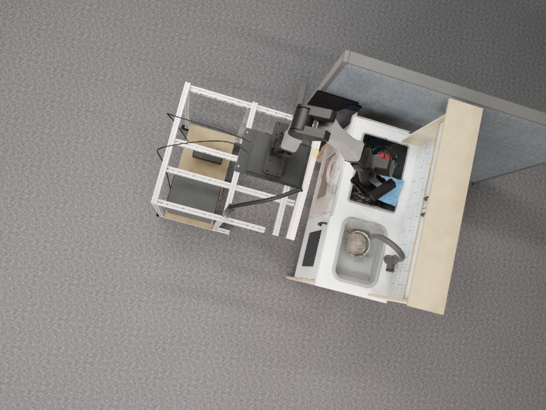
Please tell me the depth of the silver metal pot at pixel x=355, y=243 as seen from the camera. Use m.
1.98
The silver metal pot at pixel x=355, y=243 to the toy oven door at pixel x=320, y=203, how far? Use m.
0.26
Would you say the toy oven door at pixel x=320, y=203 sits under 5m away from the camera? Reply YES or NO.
YES
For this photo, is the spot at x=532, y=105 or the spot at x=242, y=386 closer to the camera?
spot at x=242, y=386
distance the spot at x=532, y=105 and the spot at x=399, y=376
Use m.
1.64
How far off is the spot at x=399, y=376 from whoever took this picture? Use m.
2.54
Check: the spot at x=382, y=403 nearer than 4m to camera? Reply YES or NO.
YES
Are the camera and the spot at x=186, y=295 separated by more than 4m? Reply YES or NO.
NO
